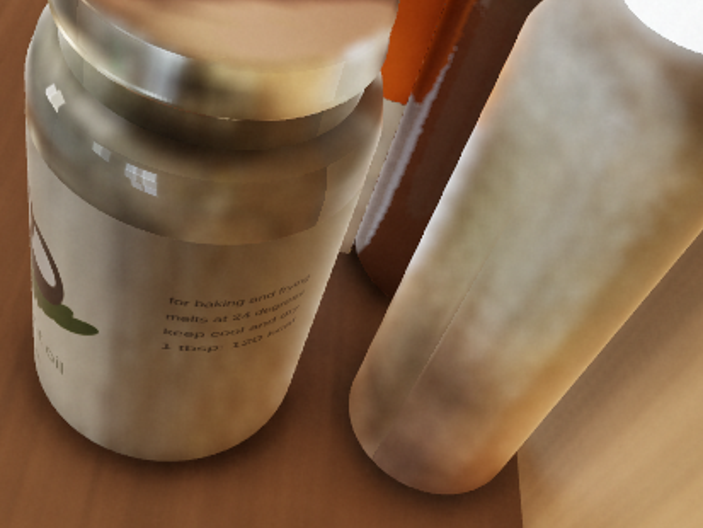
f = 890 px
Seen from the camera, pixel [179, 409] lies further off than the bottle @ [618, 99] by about 2.7 in.
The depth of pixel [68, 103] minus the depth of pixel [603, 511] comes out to -2.2 in.
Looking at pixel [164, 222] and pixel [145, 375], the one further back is pixel [145, 375].
